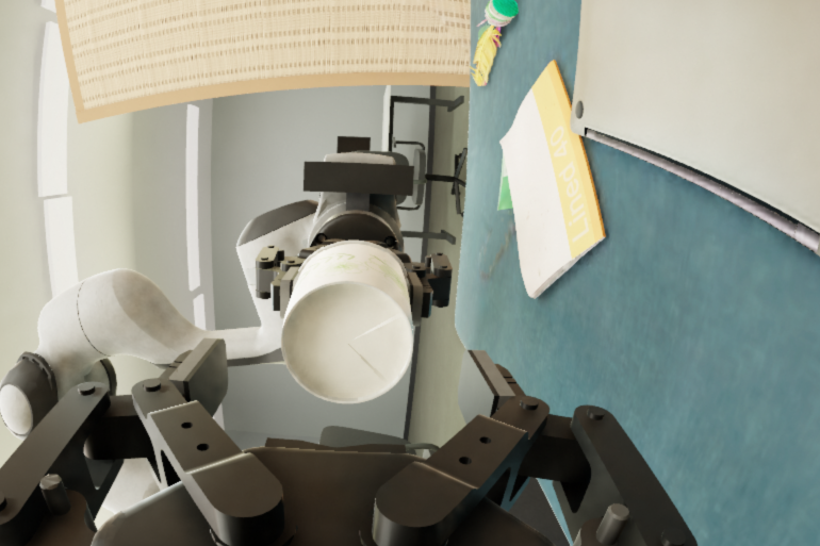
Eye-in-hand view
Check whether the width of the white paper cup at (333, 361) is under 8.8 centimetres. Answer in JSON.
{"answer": true}

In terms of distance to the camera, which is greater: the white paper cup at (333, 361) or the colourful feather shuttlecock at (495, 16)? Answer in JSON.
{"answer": "colourful feather shuttlecock"}

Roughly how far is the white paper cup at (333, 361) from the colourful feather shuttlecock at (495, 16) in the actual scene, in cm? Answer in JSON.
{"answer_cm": 52.3}

